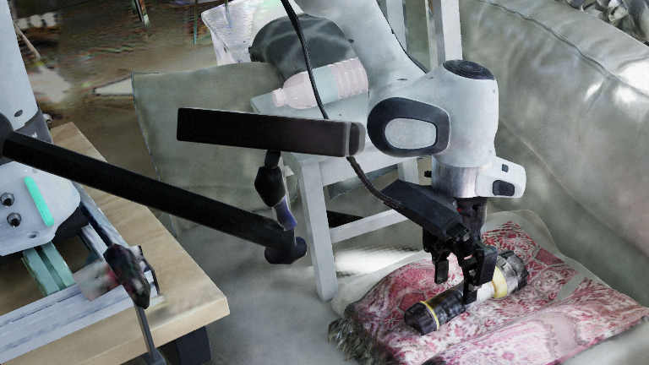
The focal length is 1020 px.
Depth reading at the spot at (448, 274)? Reply in plain English.

Somewhere near 5.0 ft.

From the camera, how far is the spot at (20, 247)? Reply in plain English.

4.2 ft or so.

Depth ordering question: the spot at (522, 98) in front of the spot at (648, 160) relative to the camera? Return a boolean.

false

Distance of the spot at (343, 302) from camera < 10 ft? Return a boolean.

true

